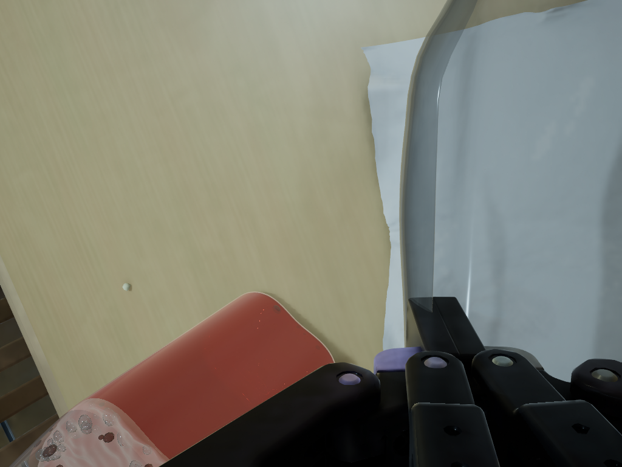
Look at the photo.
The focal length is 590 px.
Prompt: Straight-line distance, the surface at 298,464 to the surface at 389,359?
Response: 41 millimetres

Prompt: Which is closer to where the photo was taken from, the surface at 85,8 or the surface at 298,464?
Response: the surface at 298,464

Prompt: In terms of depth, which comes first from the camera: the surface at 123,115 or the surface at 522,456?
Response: the surface at 522,456

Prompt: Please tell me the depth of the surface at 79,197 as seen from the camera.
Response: 388 millimetres

